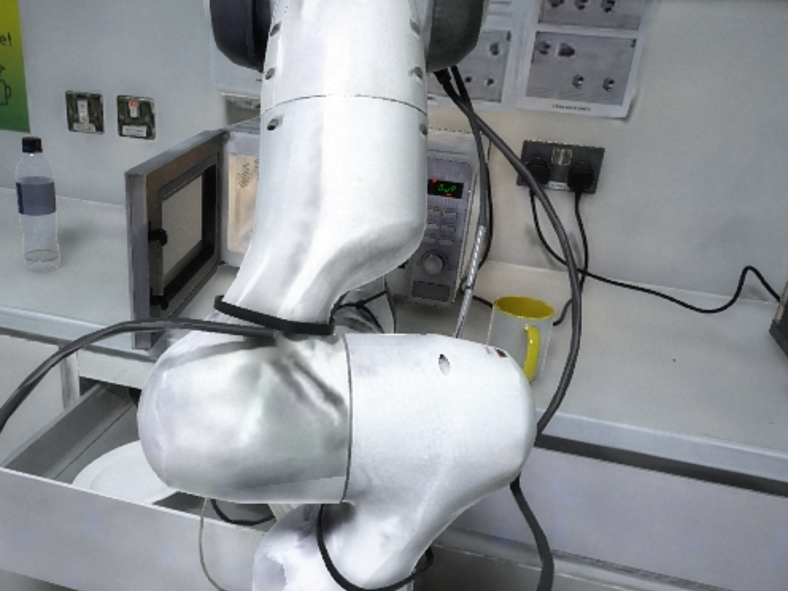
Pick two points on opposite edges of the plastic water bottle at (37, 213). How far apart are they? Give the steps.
True span ≈ 19.6 cm
Edges: (33, 154), (41, 271)
Apparent span = √((41 − 33)² + (271 − 154)²) = 117 px
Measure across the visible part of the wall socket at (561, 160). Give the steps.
True span ≈ 8.6 cm
Edges: (558, 190), (563, 143)
Apparent span = √((563 − 558)² + (190 − 143)²) = 47 px
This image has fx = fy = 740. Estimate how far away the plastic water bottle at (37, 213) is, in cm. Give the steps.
Distance = focal length × true span / apparent span = 740 × 19.6 / 117 = 124.0 cm
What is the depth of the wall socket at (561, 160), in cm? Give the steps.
Distance = focal length × true span / apparent span = 740 × 8.6 / 47 = 135.4 cm
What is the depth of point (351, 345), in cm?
45.7
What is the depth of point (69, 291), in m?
1.20
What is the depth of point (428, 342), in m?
0.47
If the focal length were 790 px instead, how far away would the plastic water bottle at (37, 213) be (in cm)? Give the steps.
Distance = focal length × true span / apparent span = 790 × 19.6 / 117 = 132.3 cm
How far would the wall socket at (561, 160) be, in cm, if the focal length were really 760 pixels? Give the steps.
Distance = focal length × true span / apparent span = 760 × 8.6 / 47 = 139.1 cm
